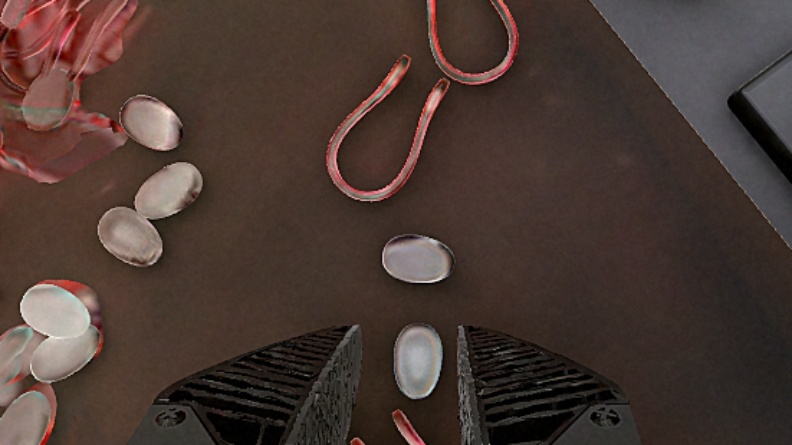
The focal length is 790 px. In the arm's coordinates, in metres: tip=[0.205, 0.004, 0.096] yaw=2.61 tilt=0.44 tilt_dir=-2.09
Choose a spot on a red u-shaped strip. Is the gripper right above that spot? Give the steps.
Red u-shaped strip: at (506, 16)
Spot straight below the gripper: (413, 342)
Gap right in the image ≈ 0.023 m
Gap up in the image ≈ 0.083 m
Image right, in the arm's axes = (cos(yaw), sin(yaw)) = (cos(2.61), sin(2.61)) = (-0.862, 0.507)
Image up, in the arm's axes = (-sin(yaw), cos(yaw)) = (-0.507, -0.862)
Move = gap right * image right + gap up * image up = 0.023 * (-0.862, 0.507) + 0.083 * (-0.507, -0.862) = (-0.062, -0.060) m
Target = tip + move = (0.205, 0.004) + (-0.062, -0.060) = (0.143, -0.056) m
Length of the move = sqrt((-0.062)^2 + (-0.060)^2) = 0.086 m
Lined up (within 0.02 m)? 0.086 >= 0.02, so no
